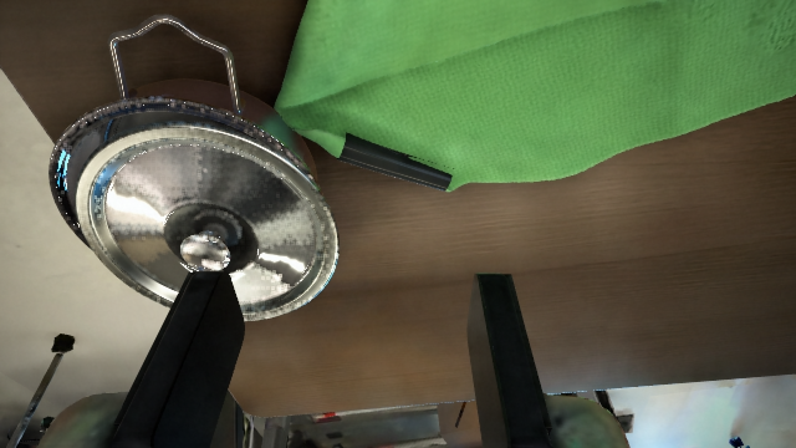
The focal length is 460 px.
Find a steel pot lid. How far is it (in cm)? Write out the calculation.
Location: (193, 218)
Opposite edges: (74, 197), (339, 241)
Size in pixels = √((339 − 74)² + (241 − 197)²) = 269 px
Actual size ≈ 9.7 cm
Depth = focal length × actual size / size in pixels = 460 × 9.7 / 269 = 16.6 cm
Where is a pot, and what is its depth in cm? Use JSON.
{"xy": [255, 117], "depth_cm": 16.2}
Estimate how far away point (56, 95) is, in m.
0.17
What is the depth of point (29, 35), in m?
0.16
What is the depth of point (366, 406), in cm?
35.8
